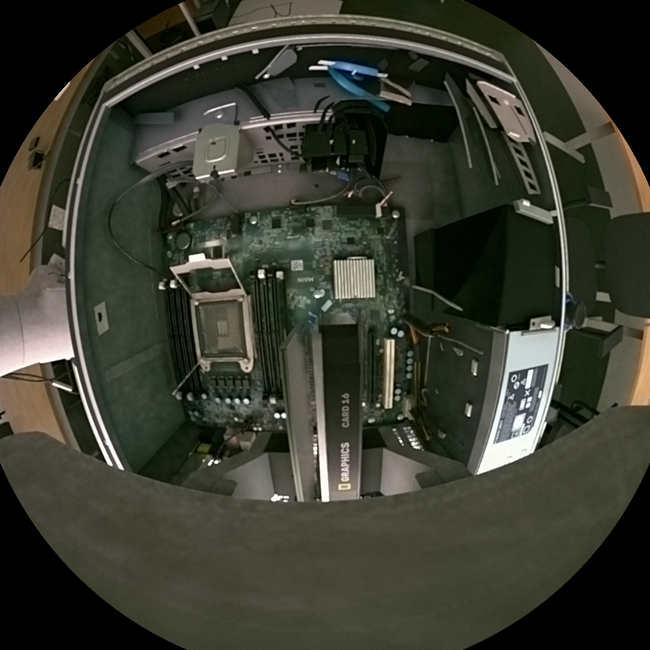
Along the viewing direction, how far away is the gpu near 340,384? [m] Estimated at 0.053 metres.
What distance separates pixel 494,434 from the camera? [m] Close to 0.140 metres.
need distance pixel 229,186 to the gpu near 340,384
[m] Roughly 0.302 metres.
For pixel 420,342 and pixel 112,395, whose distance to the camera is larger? The farther one is pixel 420,342.
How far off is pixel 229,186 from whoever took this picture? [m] That's 0.255 metres.
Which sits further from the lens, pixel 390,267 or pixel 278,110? Pixel 390,267 is further away.
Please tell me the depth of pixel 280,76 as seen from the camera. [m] It's roughly 0.150 metres from the lens.
